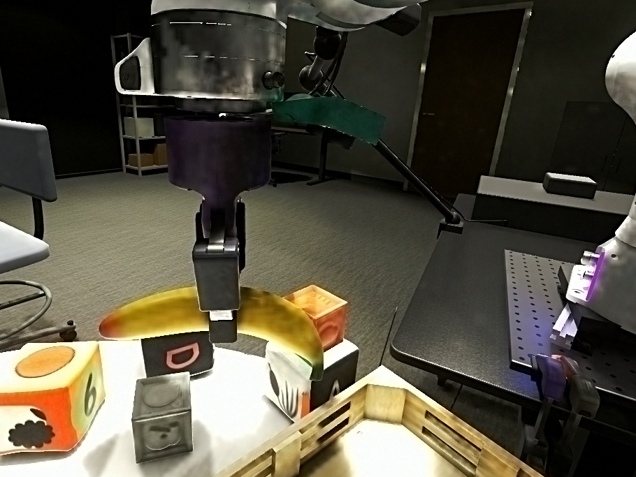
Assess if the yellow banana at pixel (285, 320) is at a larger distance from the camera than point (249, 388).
no
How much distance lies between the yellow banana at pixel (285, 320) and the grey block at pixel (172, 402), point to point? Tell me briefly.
Close to 16.7 centimetres.
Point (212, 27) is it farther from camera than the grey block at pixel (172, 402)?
no
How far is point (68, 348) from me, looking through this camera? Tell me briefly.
That's 37.8 centimetres.
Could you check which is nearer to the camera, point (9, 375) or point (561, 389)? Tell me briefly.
That's point (9, 375).
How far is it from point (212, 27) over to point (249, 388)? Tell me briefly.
About 40.6 centimetres.
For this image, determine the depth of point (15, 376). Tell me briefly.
About 33.6 centimetres.
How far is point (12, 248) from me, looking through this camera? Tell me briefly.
That's 115.2 centimetres.
